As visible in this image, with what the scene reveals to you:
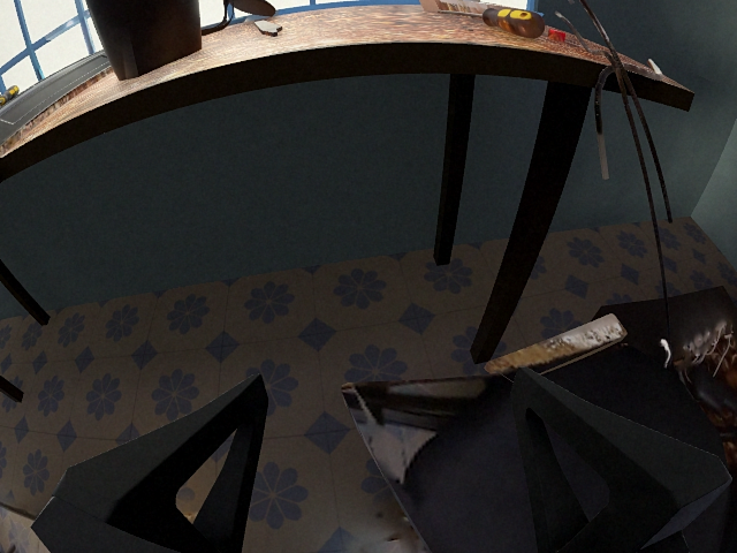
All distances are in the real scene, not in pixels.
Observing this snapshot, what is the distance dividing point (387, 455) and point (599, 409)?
0.928 feet

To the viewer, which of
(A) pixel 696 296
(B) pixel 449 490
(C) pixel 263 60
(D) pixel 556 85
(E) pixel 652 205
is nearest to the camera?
(C) pixel 263 60

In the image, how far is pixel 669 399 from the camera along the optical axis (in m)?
0.353

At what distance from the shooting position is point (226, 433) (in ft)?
0.273

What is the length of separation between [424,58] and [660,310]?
0.701 m

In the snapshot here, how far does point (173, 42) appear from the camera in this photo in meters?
0.285

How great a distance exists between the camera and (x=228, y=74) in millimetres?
230

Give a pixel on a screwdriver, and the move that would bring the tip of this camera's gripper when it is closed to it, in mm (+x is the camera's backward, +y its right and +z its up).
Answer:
(516, 20), offset (-155, 150, 310)

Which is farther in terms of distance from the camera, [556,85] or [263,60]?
[556,85]

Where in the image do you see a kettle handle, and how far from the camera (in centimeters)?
(257,7), 55.8 centimeters

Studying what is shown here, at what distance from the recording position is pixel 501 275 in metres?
0.735

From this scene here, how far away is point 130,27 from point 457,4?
1.511 ft

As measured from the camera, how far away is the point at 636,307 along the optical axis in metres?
0.540

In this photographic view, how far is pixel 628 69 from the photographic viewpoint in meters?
0.230

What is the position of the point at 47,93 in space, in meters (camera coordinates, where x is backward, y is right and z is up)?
(-0.304, -0.491, 0.280)

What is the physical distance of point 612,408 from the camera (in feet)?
1.155

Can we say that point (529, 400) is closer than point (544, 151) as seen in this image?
Yes

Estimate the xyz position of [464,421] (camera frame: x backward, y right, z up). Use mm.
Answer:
(-346, 106, -160)

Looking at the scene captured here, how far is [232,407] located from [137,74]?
395mm
